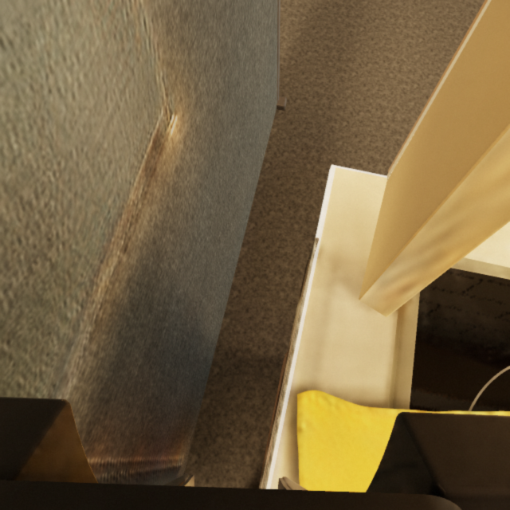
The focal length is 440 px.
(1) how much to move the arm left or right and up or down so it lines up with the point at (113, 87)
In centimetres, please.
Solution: The gripper is lined up with the point at (113, 87) once it moves 8.7 cm to the left and 11.9 cm up.
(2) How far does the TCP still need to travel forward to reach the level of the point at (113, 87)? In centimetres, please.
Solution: The along-axis distance from the fingertips to the point at (113, 87) works out to 20.3 cm.
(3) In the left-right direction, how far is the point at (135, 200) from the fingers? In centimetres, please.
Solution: The side offset from the fingertips to the point at (135, 200) works out to 9.2 cm to the left.
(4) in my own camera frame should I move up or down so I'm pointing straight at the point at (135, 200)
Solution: For pointing at the point at (135, 200), the required shift in the wrist image is up.
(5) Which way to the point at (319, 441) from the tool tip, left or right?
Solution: In the photo, the point at (319, 441) is found to the right of the gripper.
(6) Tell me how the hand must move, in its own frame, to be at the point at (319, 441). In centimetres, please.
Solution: The TCP reaches the point at (319, 441) after a tool-frame translation of 3.3 cm to the right, 1.5 cm down and 3.5 cm forward.
